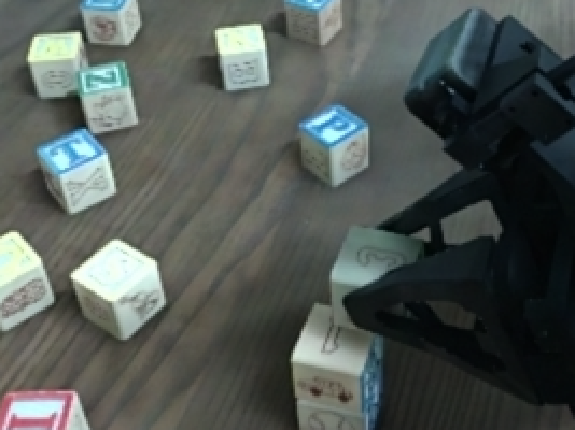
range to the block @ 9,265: 47.2 cm.
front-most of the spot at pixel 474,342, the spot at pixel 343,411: The spot at pixel 474,342.
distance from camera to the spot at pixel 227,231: 52.0 cm.
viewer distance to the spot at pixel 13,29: 68.4 cm.
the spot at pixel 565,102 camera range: 24.1 cm.
